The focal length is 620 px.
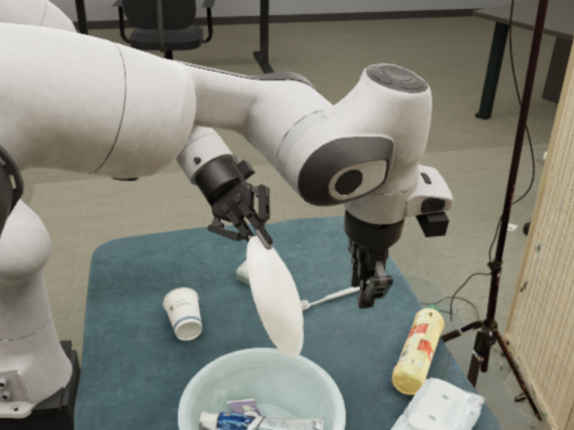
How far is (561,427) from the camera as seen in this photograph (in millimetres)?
1913

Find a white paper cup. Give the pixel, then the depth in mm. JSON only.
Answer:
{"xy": [185, 316], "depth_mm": 1221}

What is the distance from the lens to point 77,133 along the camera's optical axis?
1.492ft

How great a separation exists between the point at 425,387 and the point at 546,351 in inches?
43.83

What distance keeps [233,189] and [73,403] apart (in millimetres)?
507

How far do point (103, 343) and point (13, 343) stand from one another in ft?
0.739

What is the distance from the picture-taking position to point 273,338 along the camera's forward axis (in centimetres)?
95.1

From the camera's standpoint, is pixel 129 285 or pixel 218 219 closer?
pixel 218 219

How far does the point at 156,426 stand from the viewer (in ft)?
3.489

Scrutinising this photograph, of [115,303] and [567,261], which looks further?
[567,261]

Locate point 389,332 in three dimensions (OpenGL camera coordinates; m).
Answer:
(0.210, -0.239, -1.283)

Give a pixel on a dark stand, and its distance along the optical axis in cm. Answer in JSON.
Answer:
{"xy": [492, 336], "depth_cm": 196.1}

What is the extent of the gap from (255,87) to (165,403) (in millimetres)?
662

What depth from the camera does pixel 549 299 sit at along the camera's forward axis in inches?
77.65

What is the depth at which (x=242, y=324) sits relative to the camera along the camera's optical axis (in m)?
1.292

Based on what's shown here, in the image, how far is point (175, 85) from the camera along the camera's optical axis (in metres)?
0.505

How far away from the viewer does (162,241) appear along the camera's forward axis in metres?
1.544

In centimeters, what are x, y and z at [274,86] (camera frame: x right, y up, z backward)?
(-1.3, 14.2, -69.0)

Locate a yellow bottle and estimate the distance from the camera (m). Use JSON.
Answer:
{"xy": [416, 365], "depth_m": 1.125}

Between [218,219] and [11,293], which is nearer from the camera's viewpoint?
[11,293]

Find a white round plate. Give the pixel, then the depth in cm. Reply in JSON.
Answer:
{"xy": [271, 292], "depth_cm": 96.9}
